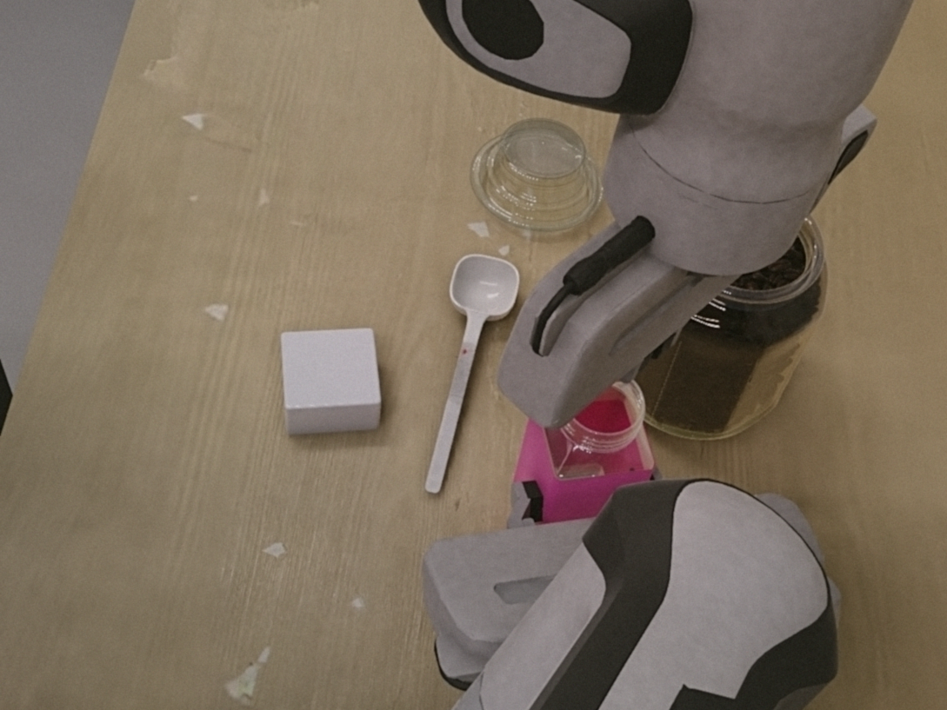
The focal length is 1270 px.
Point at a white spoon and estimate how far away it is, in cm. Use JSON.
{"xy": [496, 288], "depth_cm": 84.7}
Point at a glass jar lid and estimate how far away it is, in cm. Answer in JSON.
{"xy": [535, 183], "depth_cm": 85.8}
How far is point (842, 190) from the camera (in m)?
0.958
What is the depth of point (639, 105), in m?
0.458
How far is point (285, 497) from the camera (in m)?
0.739
